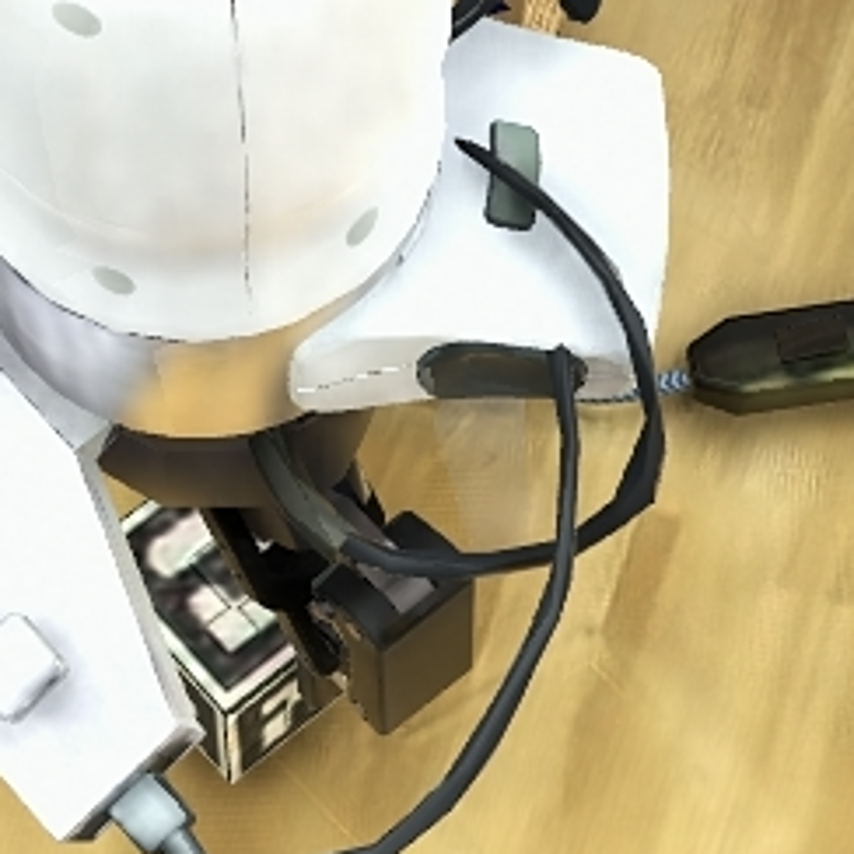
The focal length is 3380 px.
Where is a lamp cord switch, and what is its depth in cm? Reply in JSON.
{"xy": [750, 365], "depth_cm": 85.2}
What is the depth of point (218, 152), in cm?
52.9
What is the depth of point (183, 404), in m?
0.622
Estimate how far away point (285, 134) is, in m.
0.528
